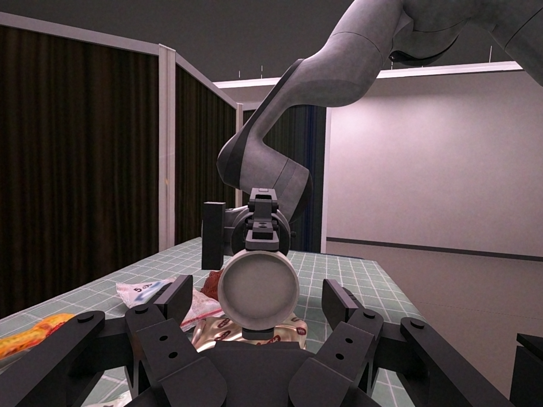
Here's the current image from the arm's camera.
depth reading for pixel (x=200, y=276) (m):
0.54
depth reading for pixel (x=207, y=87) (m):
0.96
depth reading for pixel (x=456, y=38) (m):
0.38
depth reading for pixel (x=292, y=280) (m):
0.15
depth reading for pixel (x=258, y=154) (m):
0.35
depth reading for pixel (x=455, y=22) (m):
0.32
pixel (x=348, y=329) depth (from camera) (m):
0.08
